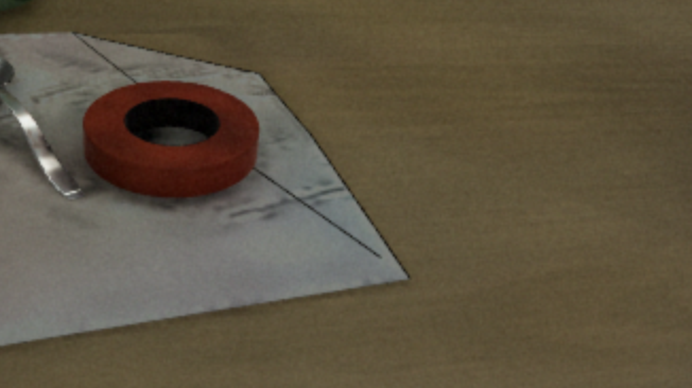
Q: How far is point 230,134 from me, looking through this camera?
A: 52.3 centimeters.
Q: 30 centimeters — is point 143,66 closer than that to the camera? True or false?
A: False.
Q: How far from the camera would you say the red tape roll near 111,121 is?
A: 52.0 centimeters.
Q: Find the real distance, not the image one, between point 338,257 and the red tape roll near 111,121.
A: 14.3 centimeters.
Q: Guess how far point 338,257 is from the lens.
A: 47.6 centimeters.
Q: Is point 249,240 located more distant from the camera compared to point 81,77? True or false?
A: False.
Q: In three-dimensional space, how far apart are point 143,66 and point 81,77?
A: 3.9 centimeters.
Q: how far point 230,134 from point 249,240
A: 7.1 centimeters.
